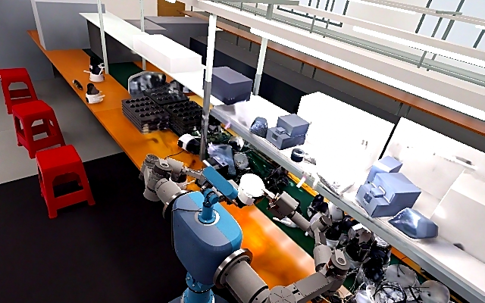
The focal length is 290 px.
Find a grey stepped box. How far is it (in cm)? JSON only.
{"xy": [295, 129], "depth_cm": 153.6}
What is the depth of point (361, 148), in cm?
146.0
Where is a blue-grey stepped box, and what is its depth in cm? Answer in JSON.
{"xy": [390, 197], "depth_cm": 116.9}
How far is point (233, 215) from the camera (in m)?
1.723
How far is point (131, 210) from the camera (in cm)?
263.7
